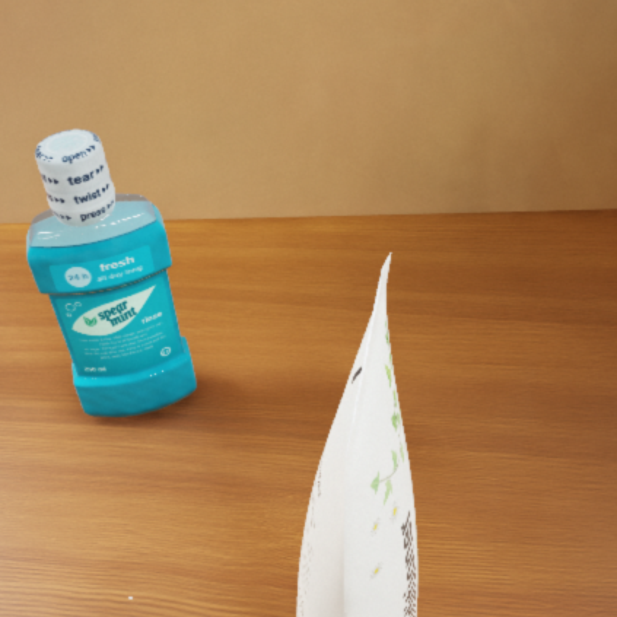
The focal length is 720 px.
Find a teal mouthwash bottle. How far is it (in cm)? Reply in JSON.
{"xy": [123, 320], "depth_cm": 40.4}
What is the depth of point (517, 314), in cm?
48.8
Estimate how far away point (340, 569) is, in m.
0.187
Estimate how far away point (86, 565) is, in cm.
38.5
